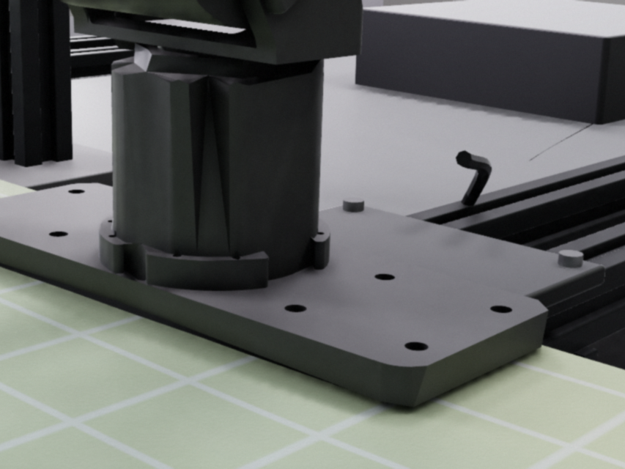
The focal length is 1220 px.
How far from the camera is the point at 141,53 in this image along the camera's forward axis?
0.352 metres

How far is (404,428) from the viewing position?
0.938 feet

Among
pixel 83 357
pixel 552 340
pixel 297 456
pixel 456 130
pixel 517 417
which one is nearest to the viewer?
pixel 297 456

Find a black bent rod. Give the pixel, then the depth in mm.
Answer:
(478, 188), 537 mm

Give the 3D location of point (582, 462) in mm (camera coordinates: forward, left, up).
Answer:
(271, -60, -51)

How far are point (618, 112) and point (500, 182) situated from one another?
0.785 ft

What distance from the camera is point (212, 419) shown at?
0.944 feet

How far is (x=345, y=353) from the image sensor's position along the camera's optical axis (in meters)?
0.300

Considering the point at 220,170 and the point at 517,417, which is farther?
the point at 220,170

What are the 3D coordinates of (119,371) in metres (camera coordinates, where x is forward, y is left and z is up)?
(0.315, 0.050, -0.035)

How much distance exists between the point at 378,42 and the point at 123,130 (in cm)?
65.6

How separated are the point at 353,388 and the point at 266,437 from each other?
0.102 ft

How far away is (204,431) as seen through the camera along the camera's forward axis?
0.281 m

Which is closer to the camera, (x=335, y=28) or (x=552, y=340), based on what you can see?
(x=335, y=28)

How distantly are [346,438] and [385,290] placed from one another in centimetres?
7.5

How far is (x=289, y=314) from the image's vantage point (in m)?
0.324

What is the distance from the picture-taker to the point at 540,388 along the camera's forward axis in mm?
312

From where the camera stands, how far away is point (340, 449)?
274mm
